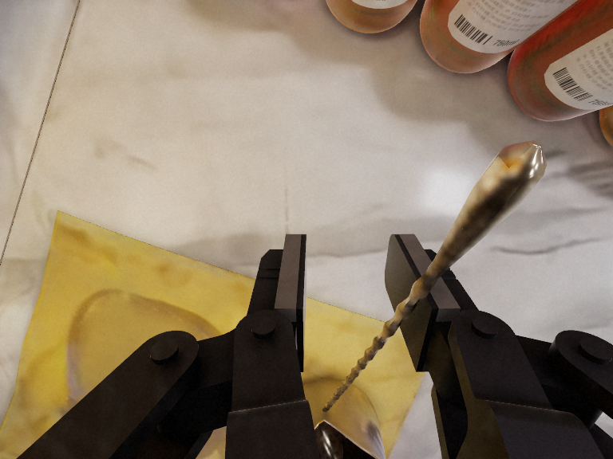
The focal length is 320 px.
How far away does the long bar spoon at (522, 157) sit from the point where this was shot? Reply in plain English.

About 42 millimeters from the camera.

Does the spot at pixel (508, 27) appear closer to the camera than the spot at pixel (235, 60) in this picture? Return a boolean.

True

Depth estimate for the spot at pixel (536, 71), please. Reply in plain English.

It's 208 millimeters away.

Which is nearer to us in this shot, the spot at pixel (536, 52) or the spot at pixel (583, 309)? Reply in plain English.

The spot at pixel (536, 52) is nearer the lens.

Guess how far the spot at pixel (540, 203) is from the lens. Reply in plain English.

Looks like 249 millimeters.

